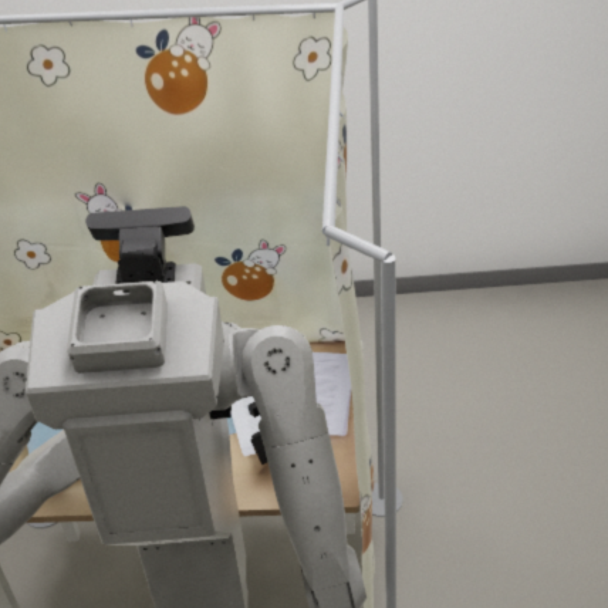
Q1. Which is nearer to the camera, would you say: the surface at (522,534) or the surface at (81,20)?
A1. The surface at (81,20) sits closer.

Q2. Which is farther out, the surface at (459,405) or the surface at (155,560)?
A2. The surface at (459,405) is the more distant one.

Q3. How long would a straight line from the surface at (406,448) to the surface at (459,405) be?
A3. My estimate is 0.9ft.

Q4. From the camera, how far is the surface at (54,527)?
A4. It's roughly 9.9ft from the lens.

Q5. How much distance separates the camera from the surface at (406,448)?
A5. 10.5ft or so.

